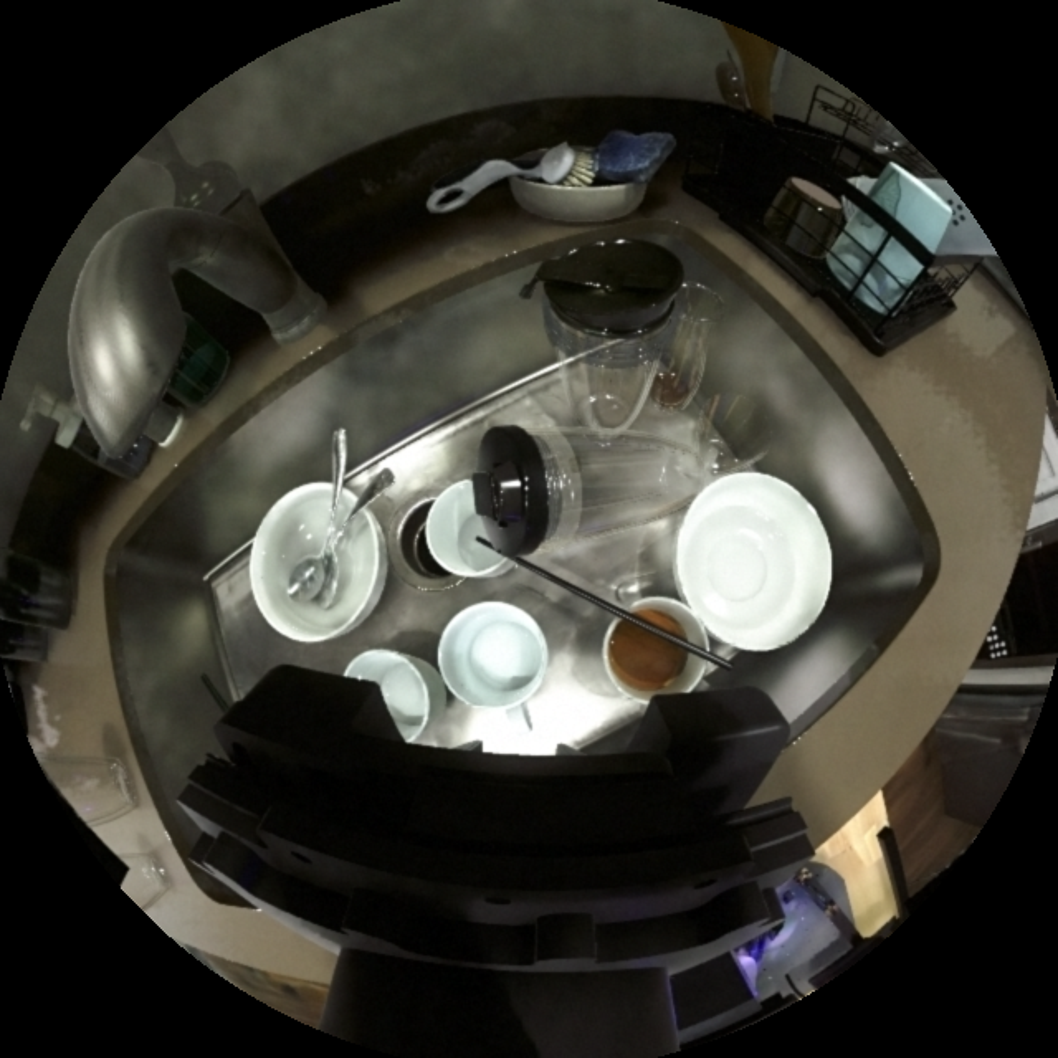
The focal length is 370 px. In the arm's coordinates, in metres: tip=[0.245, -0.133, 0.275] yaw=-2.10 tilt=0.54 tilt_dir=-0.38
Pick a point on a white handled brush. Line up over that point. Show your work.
White handled brush: pixel (562, 161)
Going straight down, the gripper lands at: (544, 679)
Offset right in the image ≈ 0.017 m
Offset up in the image ≈ 0.420 m
Image right, in the arm's axes = (cos(yaw), sin(yaw)) = (cos(-2.10), sin(-2.10)) = (-0.505, -0.863)
Image up, in the arm's axes = (-sin(yaw), cos(yaw)) = (0.863, -0.505)
Move = offset right · image right + offset up · image up = 0.017 · (-0.505, -0.863) + 0.420 · (0.863, -0.505) = (0.354, -0.227) m
Target = tip + move = (0.245, -0.133) + (0.354, -0.227) = (0.599, -0.360) m
Length of the move = √(0.354² + (-0.227)²) = 0.421 m
Lined up before the move (within 0.02 m)? 0.421 ≥ 0.02, so no
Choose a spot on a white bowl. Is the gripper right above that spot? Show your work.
White bowl: pixel (743, 586)
Going straight down, the gripper lands at: (544, 679)
Offset right in the image ≈ 0.194 m
Offset up in the image ≈ 0.092 m
Image right, in the arm's axes = (cos(yaw), sin(yaw)) = (cos(-2.10), sin(-2.10)) = (-0.505, -0.863)
Image up, in the arm's axes = (-sin(yaw), cos(yaw)) = (0.863, -0.505)
Move = offset right · image right + offset up · image up = 0.194 · (-0.505, -0.863) + 0.092 · (0.863, -0.505) = (-0.019, -0.214) m
Target = tip + move = (0.245, -0.133) + (-0.019, -0.214) = (0.226, -0.347) m
Length of the move = √((-0.019)² + (-0.214)²) = 0.215 m
Lined up (within 0.02 m)? 0.215 ≥ 0.02, so no
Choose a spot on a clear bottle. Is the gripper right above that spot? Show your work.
Clear bottle: pixel (609, 462)
Going straight down, the gripper lands at: (544, 679)
Offset right in the image ≈ 0.046 m
Offset up in the image ≈ 0.169 m
Image right, in the arm's axes = (cos(yaw), sin(yaw)) = (cos(-2.10), sin(-2.10)) = (-0.505, -0.863)
Image up, in the arm's axes = (-sin(yaw), cos(yaw)) = (0.863, -0.505)
Move = offset right · image right + offset up · image up = 0.046 · (-0.505, -0.863) + 0.169 · (0.863, -0.505) = (0.123, -0.125) m
Target = tip + move = (0.245, -0.133) + (0.123, -0.125) = (0.368, -0.258) m
Length of the move = √(0.123² + (-0.125)²) = 0.175 m
Lined up (within 0.02 m)? 0.175 ≥ 0.02, so no
